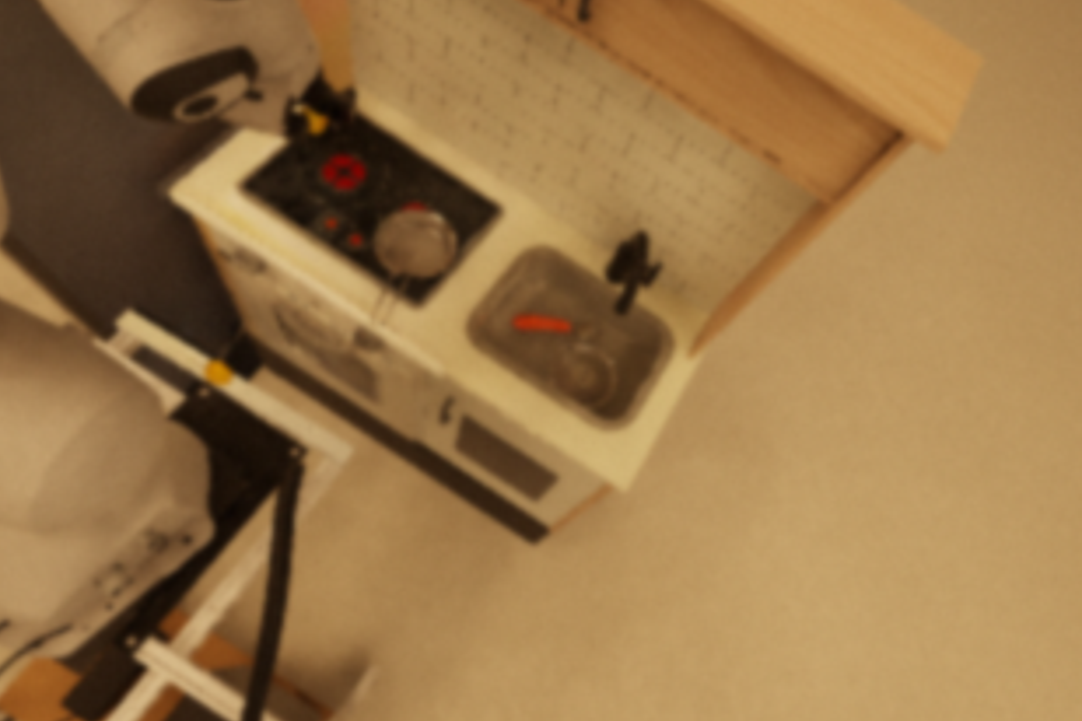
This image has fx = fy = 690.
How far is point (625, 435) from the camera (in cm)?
86.5
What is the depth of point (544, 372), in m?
0.94
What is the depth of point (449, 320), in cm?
86.5
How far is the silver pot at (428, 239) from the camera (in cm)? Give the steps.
Actual span ≈ 9.5 cm
Edges: (382, 262), (454, 236)
Apparent span = √((454 − 382)² + (262 − 236)²) = 77 px
Distance from the camera = focal length × actual span / apparent span = 690 × 9.5 / 77 = 85.1 cm
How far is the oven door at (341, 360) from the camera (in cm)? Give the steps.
Actual span ≈ 33.3 cm
Edges: (231, 287), (412, 408)
Apparent span = √((412 − 231)² + (408 − 287)²) = 218 px
Distance from the camera = focal length × actual span / apparent span = 690 × 33.3 / 218 = 105.4 cm
